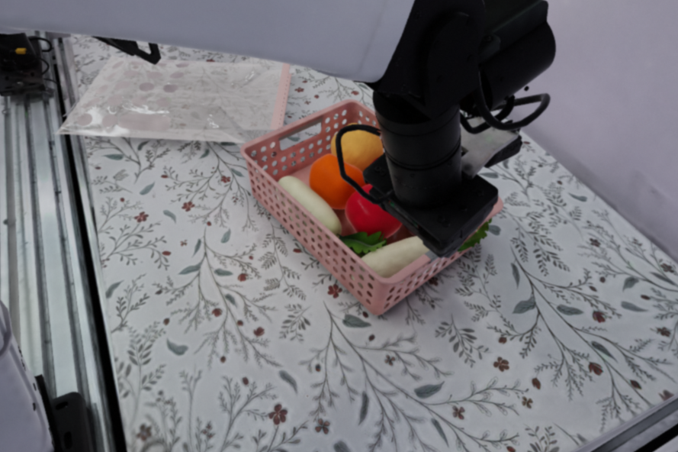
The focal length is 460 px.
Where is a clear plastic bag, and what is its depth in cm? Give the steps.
Pixel: (239, 88)
Edge pixels: (85, 91), (286, 105)
Size in the image = √((286 − 85)² + (105 − 91)²) = 201 px
Actual size ≈ 34.9 cm
Distance from the camera = focal length × actual size / size in the image = 460 × 34.9 / 201 = 79.9 cm
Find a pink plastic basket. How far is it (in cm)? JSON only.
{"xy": [339, 252], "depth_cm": 53.2}
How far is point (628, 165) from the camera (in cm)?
68.9
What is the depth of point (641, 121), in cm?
65.0
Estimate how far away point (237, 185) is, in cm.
69.2
